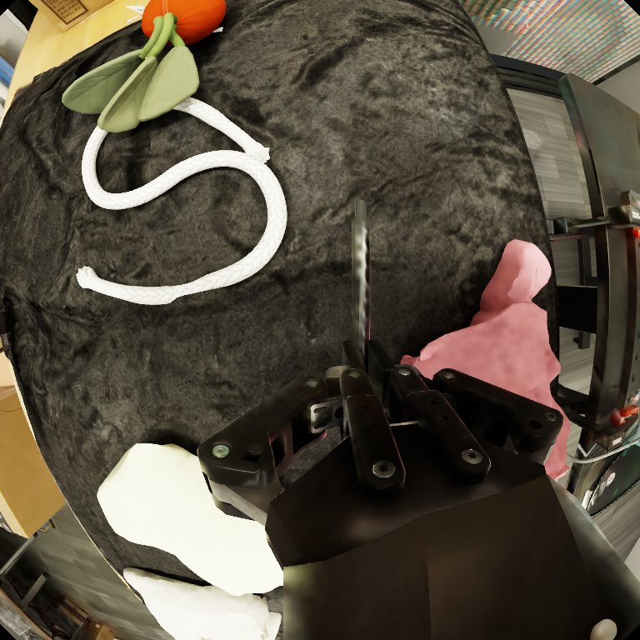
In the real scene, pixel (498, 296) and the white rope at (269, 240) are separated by 173 millimetres, point to point.
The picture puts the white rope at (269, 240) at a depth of 202 millimetres.
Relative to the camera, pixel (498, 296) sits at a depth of 201 millimetres.
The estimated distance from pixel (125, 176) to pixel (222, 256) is 119 millimetres.
